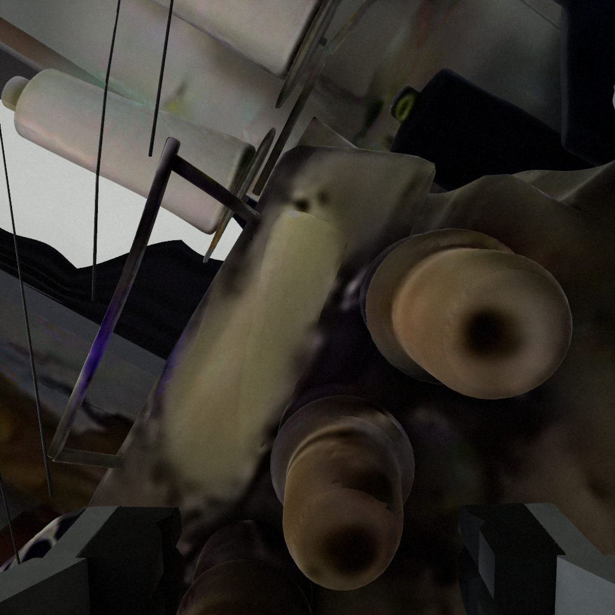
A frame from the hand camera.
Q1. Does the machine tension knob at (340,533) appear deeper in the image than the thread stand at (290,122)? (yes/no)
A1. no

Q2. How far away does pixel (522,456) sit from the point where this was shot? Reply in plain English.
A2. Seen from the camera, pixel (522,456) lies at a depth of 107 mm.

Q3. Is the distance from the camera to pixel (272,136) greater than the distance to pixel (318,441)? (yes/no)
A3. yes

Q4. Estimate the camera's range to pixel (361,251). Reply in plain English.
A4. The range from the camera to pixel (361,251) is 109 mm.

